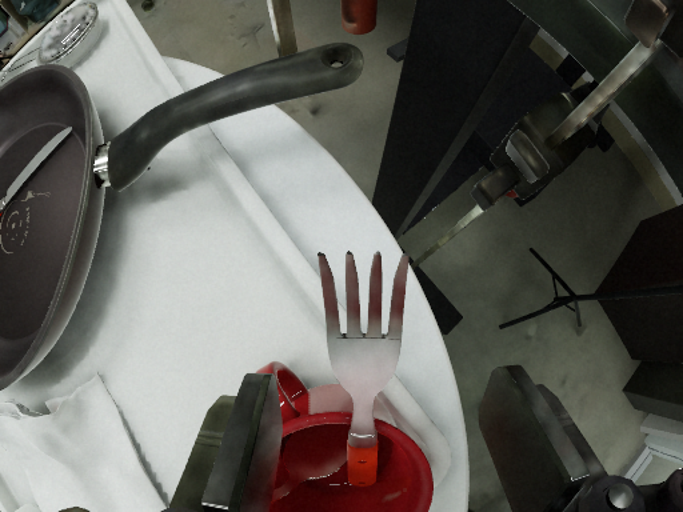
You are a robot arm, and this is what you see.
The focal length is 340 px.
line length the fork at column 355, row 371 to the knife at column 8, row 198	38 centimeters
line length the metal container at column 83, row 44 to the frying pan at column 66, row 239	23 centimeters
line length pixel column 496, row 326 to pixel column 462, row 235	29 centimeters
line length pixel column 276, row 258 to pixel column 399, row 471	15 centimeters
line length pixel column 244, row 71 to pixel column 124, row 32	26 centimeters
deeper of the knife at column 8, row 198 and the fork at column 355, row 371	The knife
